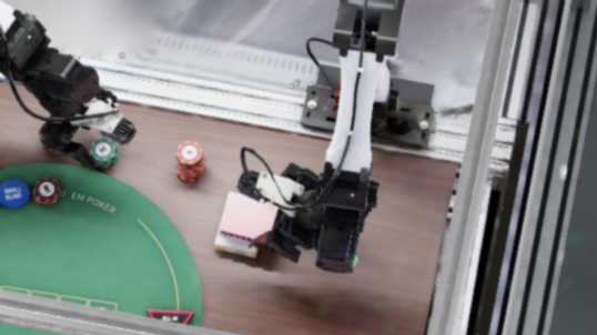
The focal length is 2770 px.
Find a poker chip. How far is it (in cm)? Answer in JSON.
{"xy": [46, 189], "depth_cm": 425.2}
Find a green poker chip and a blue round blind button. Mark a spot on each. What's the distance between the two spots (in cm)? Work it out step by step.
Green poker chip: at (108, 150), depth ≈ 425.9 cm
Blue round blind button: at (10, 195), depth ≈ 425.1 cm
Difference in the image plane ≈ 16.5 cm
Depth difference = 425.9 − 425.1 = 0.8 cm
Straight-line distance = √(difference in the image plane² + depth difference²) = √(16.5² + 0.8²) = 16.5 cm
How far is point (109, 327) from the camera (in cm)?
310.7
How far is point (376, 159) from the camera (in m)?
4.295
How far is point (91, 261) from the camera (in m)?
4.217
